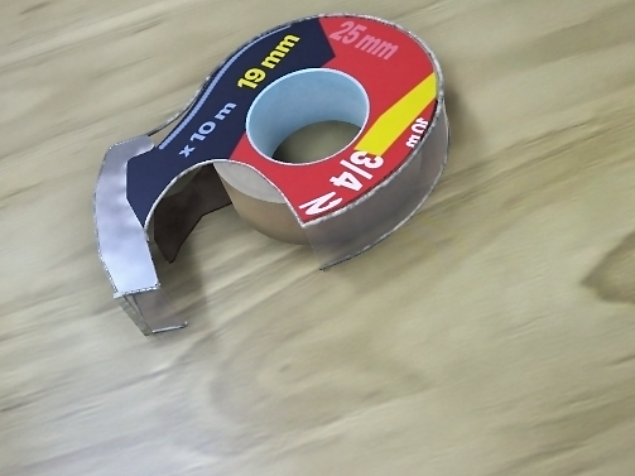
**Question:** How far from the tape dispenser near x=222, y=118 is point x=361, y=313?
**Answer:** 5.8 cm.

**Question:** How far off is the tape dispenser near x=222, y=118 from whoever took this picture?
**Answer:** 21.1 cm.

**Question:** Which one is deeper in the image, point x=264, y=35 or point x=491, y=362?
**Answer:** Point x=264, y=35.

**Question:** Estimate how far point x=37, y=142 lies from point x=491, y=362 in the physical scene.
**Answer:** 14.1 cm.

